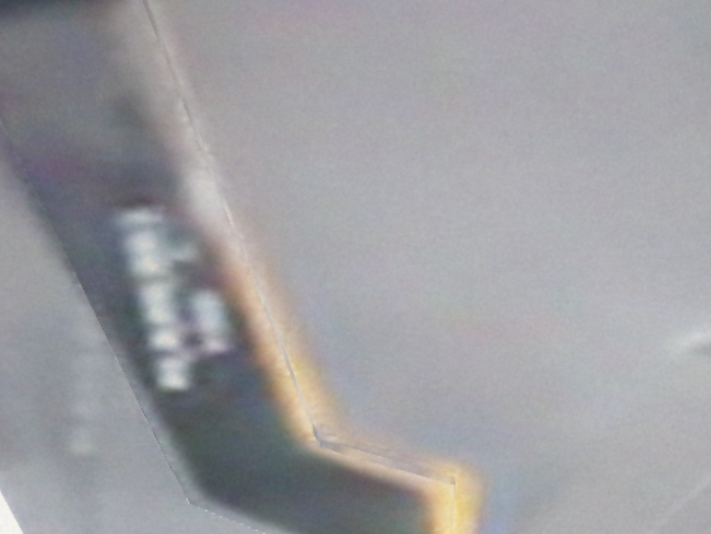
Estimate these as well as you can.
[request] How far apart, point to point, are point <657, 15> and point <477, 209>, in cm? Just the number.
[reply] 1.8
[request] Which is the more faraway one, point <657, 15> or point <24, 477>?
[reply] point <24, 477>
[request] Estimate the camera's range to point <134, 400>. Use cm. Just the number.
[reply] 11.8
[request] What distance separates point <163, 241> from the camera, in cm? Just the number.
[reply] 10.0
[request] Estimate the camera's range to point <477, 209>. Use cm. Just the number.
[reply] 9.9
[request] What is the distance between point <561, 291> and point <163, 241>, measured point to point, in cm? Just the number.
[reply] 2.4
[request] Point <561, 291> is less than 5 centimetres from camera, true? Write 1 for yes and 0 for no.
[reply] 0
